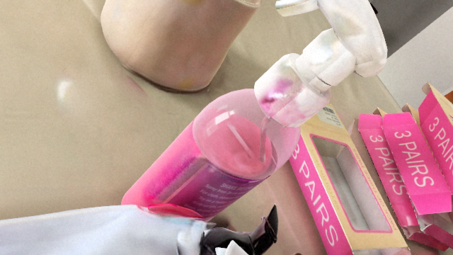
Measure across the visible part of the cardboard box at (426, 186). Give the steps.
Actual size: about 19.7 cm
Opposite edges: (398, 112), (450, 247)
Apparent size = sqrt((450 - 398)^2 + (247 - 112)^2) = 145 px
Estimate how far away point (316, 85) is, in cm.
14.2
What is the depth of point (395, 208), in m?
0.437
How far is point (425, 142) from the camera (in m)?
0.481
